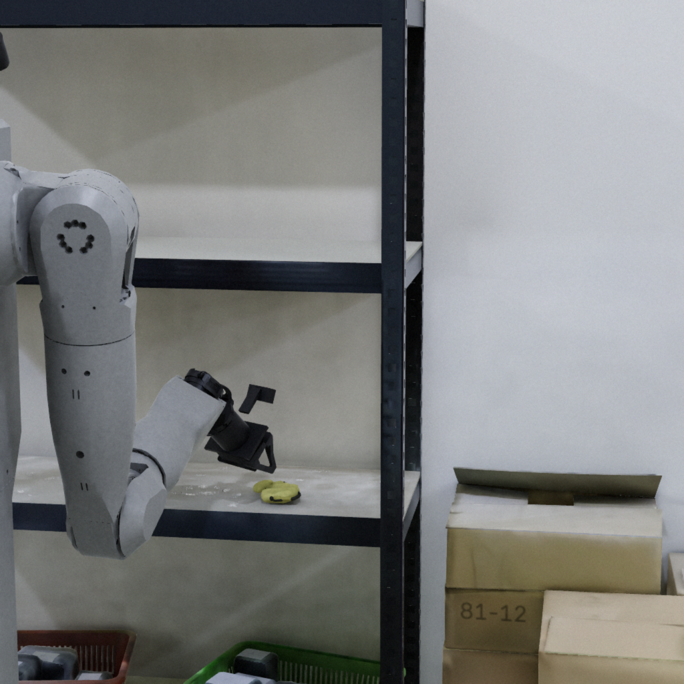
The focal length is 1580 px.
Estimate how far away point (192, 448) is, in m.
2.367
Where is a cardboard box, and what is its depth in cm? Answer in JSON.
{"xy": [533, 543], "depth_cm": 260.4}
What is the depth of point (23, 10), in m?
2.526
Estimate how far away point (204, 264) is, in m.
2.552
